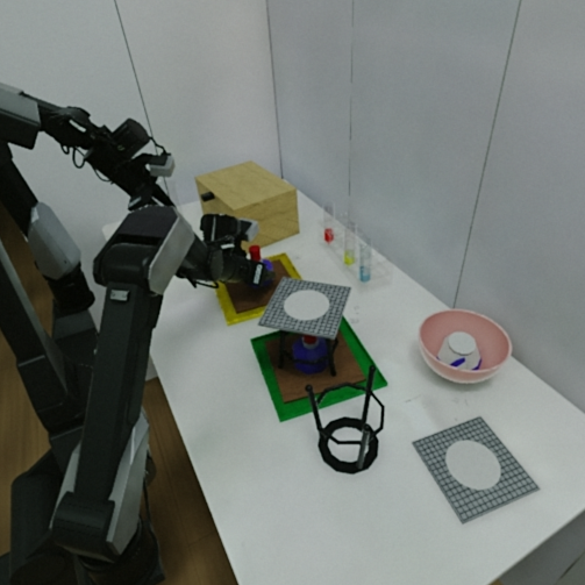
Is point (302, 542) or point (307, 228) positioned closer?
point (302, 542)

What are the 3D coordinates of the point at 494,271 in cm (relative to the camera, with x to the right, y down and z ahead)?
(35.9, -3.8, 74.1)

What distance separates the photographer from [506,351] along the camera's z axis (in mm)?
701

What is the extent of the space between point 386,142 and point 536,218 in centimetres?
37.0

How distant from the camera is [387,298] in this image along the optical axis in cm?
92.1

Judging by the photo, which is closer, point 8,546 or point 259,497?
point 259,497

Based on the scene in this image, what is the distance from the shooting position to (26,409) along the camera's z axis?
165.7cm

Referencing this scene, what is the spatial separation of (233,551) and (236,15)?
3.988 feet

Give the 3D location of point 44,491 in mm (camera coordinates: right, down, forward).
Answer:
(-532, 426, 933)

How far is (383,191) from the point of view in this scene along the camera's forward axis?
959mm

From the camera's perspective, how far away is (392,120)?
0.846 metres

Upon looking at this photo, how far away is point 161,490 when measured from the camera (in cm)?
137.1

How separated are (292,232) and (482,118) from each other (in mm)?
580

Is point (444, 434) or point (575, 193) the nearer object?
point (575, 193)

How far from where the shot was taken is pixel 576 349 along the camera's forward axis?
25.61 inches

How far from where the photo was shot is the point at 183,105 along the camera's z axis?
117.9cm

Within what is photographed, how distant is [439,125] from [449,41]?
0.429 feet
